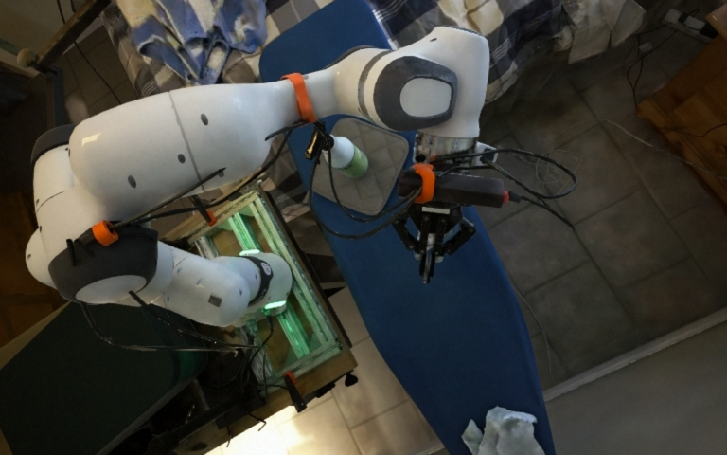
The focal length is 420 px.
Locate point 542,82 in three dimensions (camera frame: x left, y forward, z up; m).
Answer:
(-0.738, 1.742, 0.594)

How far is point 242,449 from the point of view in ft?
6.473

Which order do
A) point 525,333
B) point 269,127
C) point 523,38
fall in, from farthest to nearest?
point 523,38 > point 525,333 > point 269,127

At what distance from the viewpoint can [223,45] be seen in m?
1.350

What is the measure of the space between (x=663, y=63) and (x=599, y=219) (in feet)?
2.239

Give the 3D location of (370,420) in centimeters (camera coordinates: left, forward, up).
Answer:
(-3.1, 184.5, -84.0)

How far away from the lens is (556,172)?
1.767m

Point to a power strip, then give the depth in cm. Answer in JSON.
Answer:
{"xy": [669, 19], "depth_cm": 169.7}

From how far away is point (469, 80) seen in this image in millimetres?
530

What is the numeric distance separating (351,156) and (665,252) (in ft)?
4.660

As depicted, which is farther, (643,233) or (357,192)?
(643,233)

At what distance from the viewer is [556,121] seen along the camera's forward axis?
5.867 feet

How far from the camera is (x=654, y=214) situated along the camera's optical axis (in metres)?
1.662

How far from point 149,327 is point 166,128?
0.756 m

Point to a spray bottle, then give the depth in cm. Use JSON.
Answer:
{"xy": [356, 161], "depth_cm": 94.9}

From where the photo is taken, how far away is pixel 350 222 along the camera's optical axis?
40.91 inches

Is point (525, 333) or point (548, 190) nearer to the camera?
point (525, 333)

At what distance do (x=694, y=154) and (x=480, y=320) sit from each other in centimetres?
121.9

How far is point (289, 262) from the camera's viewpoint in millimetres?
1124
